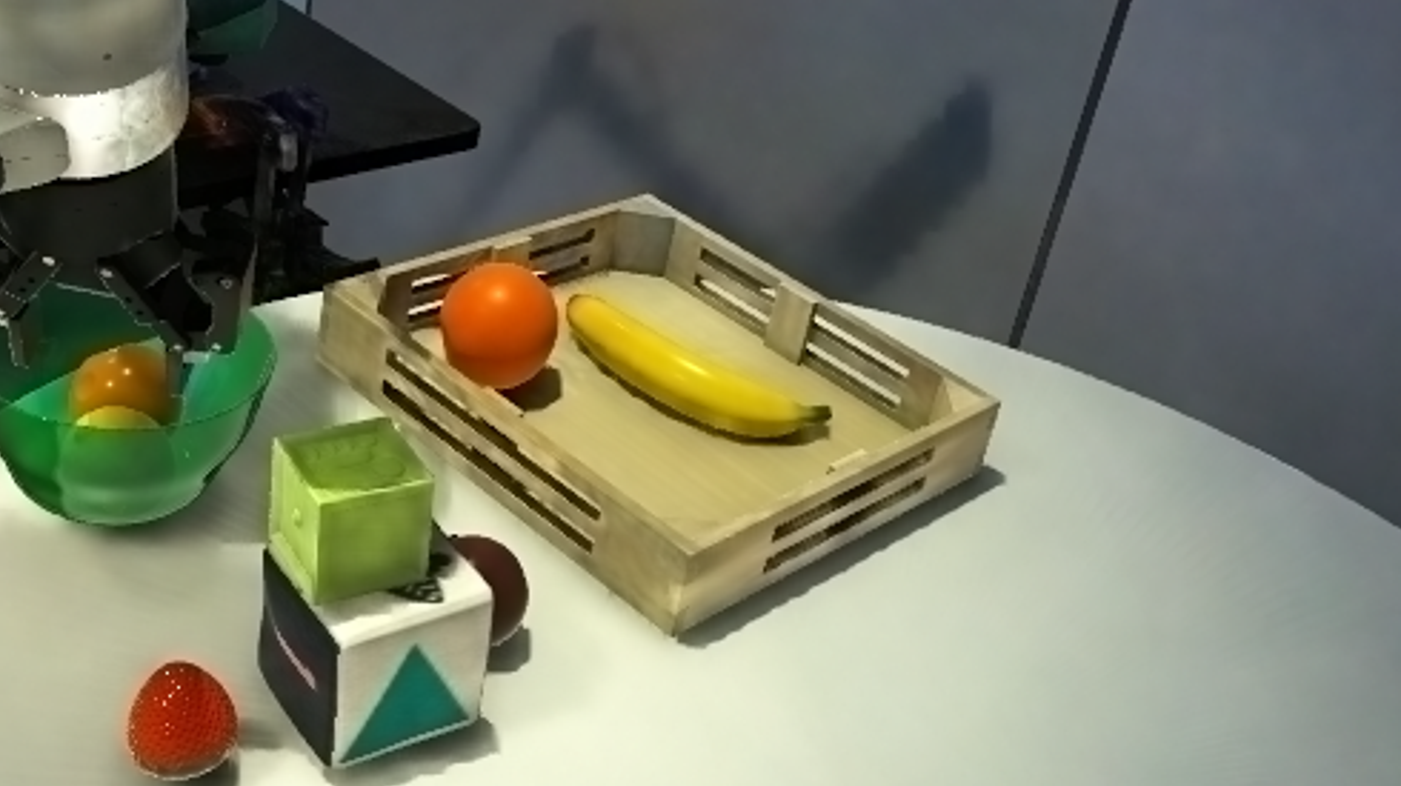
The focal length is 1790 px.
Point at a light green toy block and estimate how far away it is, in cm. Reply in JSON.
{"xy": [358, 473], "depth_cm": 76.5}
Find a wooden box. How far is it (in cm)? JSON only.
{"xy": [727, 538], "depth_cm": 89.7}
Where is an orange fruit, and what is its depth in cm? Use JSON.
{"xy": [478, 332], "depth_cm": 103.4}
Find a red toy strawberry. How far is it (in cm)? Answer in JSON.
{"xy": [172, 727], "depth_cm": 73.9}
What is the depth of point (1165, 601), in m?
1.01
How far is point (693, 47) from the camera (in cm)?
210.8
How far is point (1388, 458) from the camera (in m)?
1.60
